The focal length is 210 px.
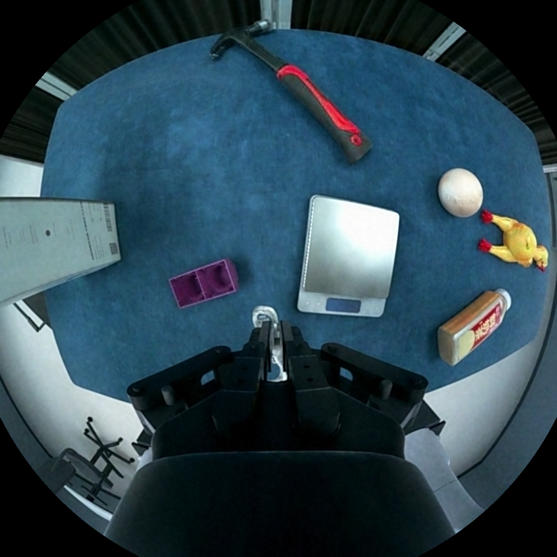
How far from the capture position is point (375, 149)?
20.6cm

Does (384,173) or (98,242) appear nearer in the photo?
(98,242)

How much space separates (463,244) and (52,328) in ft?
2.361

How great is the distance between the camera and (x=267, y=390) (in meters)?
0.075

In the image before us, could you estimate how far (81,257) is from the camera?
0.151 m

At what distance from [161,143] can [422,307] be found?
1.295 ft

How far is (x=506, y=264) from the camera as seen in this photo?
0.768ft

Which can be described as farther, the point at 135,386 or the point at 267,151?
the point at 267,151

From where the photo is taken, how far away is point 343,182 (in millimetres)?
213

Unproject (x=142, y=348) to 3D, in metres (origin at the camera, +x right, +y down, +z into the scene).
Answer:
(-0.186, 0.097, 0.243)

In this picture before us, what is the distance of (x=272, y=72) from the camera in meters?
0.185

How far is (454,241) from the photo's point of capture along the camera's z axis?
226mm

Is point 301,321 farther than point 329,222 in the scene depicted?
Yes

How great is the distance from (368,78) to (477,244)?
0.291m

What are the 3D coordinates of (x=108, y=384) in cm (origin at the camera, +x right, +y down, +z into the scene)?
(-29.5, 18.3, 25.6)

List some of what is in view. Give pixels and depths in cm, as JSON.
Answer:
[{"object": "beige bottle", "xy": [465, 333], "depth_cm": 20.7}, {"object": "purple holder", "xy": [186, 295], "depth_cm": 21.1}, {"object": "digital scale", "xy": [354, 254], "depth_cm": 21.0}, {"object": "pale ball", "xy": [457, 190], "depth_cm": 17.0}, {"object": "yellow rubber chicken", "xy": [513, 243], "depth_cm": 19.3}]

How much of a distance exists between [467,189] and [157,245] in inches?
14.40

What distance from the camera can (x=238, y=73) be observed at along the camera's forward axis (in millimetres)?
184
